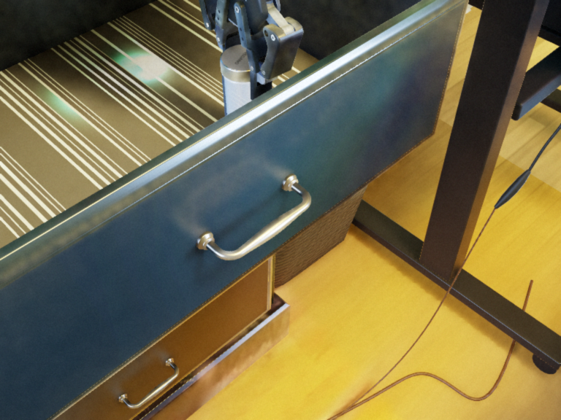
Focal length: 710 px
depth from camera for the spot at pixel (122, 412)
Tell me briefly.

Looks like 118.3 centimetres.

For this image, is the spot at pixel (347, 63) less than 100 centimetres away from the camera? Answer yes or no.

yes

If you measured from the camera, would the spot at pixel (404, 168) or the spot at pixel (501, 63) be closer? Answer in a sentence.

The spot at pixel (501, 63) is closer.

Looking at this photo, what's the depth of the spot at pixel (470, 162)? Tell me briefly.

127.6 centimetres from the camera.

Tell me if the spot at pixel (395, 311) is farther away than the spot at pixel (340, 162). Answer yes or no.

yes

The spot at pixel (470, 162) is how far from the spot at pixel (395, 311)? Tell me briefly.

approx 41.6 centimetres

Checking: how far is the spot at pixel (404, 168) from the spot at pixel (340, 162)? Tell me briefly.

Straight line: 120.4 centimetres.

